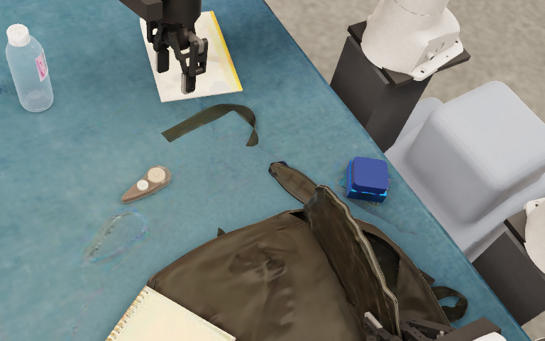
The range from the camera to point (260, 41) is 1.195 m.
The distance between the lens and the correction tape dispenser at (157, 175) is 0.971 m.
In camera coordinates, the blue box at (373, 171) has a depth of 1.012 m.
